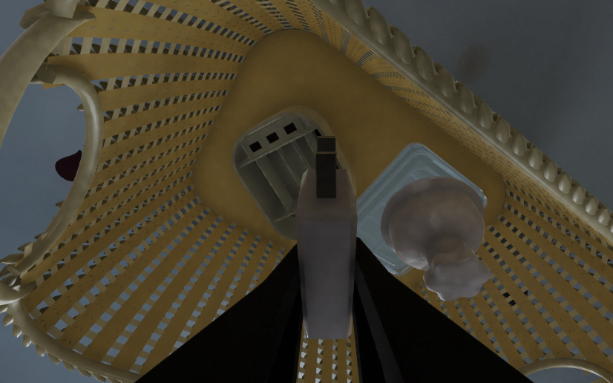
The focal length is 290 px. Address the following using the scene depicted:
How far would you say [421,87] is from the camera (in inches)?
2.01

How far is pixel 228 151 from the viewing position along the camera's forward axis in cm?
15.9

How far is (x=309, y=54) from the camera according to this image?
0.430ft

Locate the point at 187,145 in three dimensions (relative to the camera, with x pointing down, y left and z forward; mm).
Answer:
(-21, 54, 142)

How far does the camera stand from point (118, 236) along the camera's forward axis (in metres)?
0.13

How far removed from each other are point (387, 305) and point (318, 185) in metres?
0.04

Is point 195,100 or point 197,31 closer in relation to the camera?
point 197,31

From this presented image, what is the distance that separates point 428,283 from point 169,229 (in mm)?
127

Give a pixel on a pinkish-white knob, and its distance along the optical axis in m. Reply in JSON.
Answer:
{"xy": [446, 226], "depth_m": 0.126}

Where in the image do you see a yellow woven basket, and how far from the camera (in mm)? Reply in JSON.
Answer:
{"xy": [268, 75], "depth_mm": 137}

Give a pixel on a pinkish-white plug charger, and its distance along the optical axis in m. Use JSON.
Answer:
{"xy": [330, 277], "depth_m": 0.093}

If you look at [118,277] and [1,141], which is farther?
[118,277]

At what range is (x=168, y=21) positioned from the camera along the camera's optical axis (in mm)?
79

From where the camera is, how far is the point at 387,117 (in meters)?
0.14

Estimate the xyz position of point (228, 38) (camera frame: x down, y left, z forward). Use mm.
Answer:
(-56, 27, 111)

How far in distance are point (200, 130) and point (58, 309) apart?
0.279 feet

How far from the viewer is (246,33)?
0.383 feet

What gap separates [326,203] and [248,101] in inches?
3.21

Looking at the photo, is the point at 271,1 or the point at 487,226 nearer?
the point at 271,1

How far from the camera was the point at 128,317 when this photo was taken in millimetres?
125
